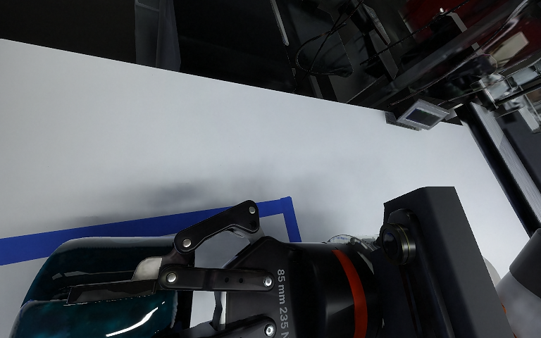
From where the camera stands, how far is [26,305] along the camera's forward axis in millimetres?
102

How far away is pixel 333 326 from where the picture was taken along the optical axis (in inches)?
4.86

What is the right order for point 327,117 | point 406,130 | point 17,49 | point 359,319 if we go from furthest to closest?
point 406,130
point 327,117
point 17,49
point 359,319

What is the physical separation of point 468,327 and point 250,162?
0.304 m

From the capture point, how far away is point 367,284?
0.468 feet

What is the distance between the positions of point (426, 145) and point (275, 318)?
852mm

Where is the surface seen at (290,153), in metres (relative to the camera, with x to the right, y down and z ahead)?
(0.039, -0.030, 0.411)

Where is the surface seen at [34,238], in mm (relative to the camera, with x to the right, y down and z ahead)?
(-228, 67, 203)

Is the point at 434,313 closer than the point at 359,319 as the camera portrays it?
Yes

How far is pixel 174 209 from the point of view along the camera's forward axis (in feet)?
0.896

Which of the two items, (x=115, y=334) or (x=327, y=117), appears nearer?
(x=115, y=334)

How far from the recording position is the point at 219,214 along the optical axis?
0.141 m

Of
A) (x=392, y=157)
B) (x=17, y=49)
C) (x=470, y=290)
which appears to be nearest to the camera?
(x=470, y=290)

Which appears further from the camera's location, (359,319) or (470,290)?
(359,319)

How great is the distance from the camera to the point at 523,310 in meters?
0.128

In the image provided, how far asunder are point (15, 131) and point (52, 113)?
3.8 centimetres

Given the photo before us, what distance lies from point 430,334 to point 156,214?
0.272 meters

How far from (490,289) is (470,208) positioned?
89.6 cm

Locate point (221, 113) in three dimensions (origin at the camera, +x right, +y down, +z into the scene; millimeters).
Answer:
(-85, -96, 365)

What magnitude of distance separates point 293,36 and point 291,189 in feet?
3.070

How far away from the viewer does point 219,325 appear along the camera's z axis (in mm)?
121

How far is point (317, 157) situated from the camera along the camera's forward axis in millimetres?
445

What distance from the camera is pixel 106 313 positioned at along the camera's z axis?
4.13 inches
